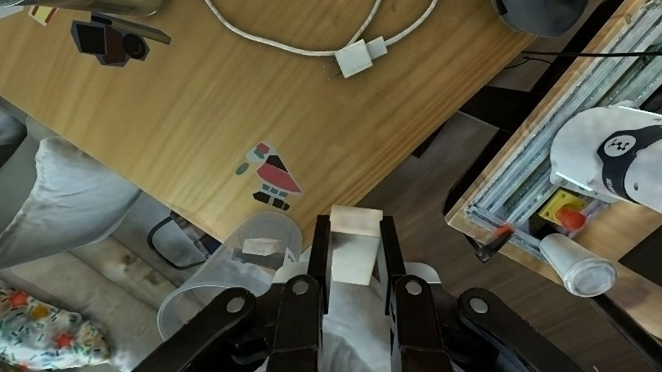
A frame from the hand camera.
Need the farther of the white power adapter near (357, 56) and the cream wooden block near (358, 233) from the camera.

the white power adapter

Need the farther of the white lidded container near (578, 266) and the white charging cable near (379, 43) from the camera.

the white lidded container

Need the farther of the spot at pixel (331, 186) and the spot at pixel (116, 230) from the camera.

the spot at pixel (116, 230)

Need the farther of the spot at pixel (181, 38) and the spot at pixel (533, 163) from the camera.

the spot at pixel (533, 163)

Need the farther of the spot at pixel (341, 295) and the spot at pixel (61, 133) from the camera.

the spot at pixel (341, 295)

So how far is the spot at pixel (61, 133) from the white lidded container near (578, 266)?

approximately 82.1 centimetres

